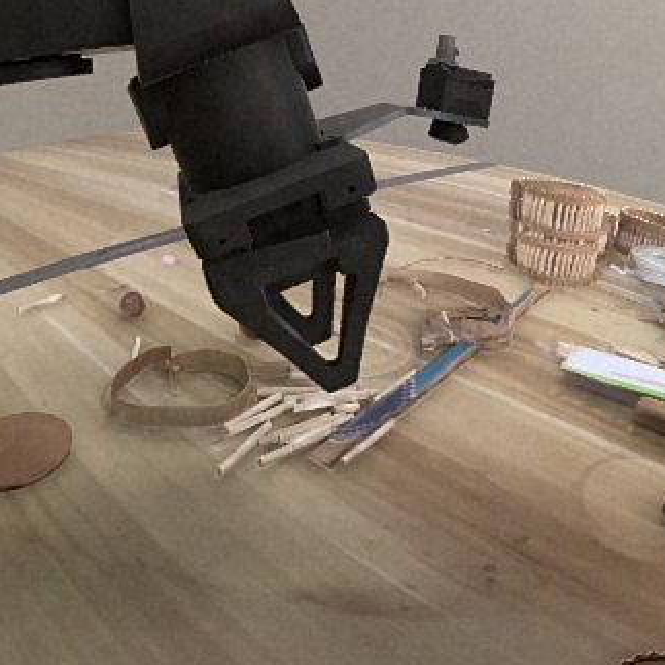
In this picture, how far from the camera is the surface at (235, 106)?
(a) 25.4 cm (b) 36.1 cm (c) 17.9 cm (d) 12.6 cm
(c) 17.9 cm
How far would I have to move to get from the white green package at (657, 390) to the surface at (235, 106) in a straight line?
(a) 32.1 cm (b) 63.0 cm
(a) 32.1 cm
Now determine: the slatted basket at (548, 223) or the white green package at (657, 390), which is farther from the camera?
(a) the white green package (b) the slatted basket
(b) the slatted basket
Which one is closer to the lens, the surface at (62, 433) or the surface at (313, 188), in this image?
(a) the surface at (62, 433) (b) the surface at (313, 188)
(b) the surface at (313, 188)
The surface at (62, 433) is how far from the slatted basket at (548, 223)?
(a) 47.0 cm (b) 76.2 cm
(a) 47.0 cm
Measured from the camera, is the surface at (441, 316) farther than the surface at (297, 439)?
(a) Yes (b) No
(a) Yes
